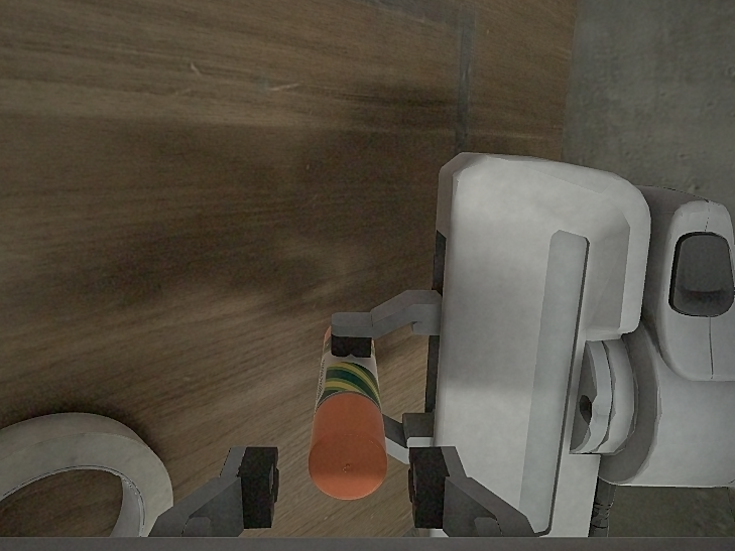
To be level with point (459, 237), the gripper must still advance 4.5 centimetres.
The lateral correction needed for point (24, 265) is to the left.
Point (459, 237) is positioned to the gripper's right.
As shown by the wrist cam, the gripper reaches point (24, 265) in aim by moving up.
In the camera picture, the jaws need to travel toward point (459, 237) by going up.
